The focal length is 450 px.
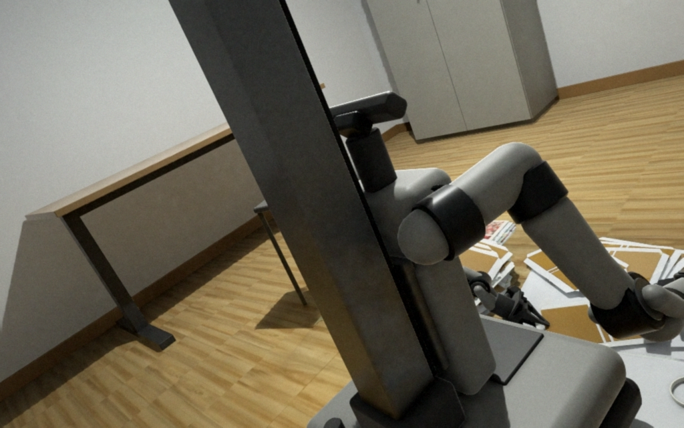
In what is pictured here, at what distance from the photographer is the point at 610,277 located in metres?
0.65

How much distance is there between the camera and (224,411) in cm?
141.5

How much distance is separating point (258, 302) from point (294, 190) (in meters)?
1.52

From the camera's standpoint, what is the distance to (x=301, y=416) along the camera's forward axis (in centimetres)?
125.8

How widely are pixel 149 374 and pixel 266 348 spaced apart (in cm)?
54.9

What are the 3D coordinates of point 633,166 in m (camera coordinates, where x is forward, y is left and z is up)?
(1.817, -1.169, 0.192)

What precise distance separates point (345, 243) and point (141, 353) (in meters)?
1.75

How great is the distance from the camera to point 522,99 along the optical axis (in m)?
2.76

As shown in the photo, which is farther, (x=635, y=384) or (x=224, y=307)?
(x=224, y=307)

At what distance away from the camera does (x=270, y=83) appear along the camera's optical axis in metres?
0.58

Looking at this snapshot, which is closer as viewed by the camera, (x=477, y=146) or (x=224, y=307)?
(x=224, y=307)

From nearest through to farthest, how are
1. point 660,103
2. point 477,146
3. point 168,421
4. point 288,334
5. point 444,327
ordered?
point 444,327 → point 168,421 → point 288,334 → point 660,103 → point 477,146

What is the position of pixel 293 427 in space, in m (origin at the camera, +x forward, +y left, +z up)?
(1.232, 0.132, -0.580)

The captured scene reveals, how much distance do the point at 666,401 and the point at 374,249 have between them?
0.69 metres

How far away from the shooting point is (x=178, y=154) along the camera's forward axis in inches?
78.47

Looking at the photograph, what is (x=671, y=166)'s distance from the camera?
1.70 m

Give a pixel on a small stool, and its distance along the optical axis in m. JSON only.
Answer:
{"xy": [263, 206], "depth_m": 1.676}

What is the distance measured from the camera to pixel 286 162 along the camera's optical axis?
0.60m
